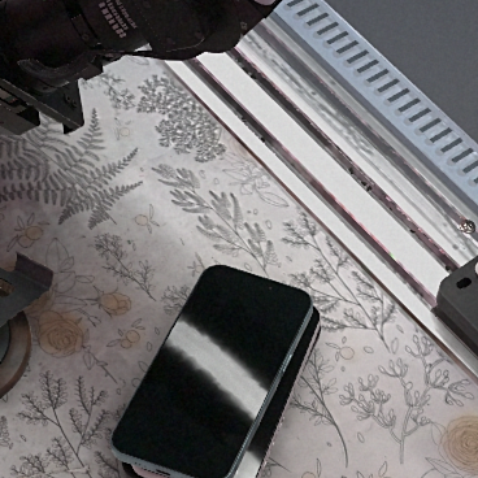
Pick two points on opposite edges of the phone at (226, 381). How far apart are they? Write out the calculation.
Actual size ≈ 7.3 cm
Opposite edges: (158, 349), (268, 402)
Size in the image = √((268 - 158)² + (402 - 349)²) = 122 px
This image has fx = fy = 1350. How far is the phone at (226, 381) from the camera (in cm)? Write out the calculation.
Depth = focal length × actual size / size in the image = 1350 × 7.3 / 122 = 80.8 cm
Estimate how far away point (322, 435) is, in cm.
79.6
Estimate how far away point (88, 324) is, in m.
0.812
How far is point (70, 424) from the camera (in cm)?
77.5
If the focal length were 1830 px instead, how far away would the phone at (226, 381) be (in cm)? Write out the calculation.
Depth = focal length × actual size / size in the image = 1830 × 7.3 / 122 = 109.5 cm
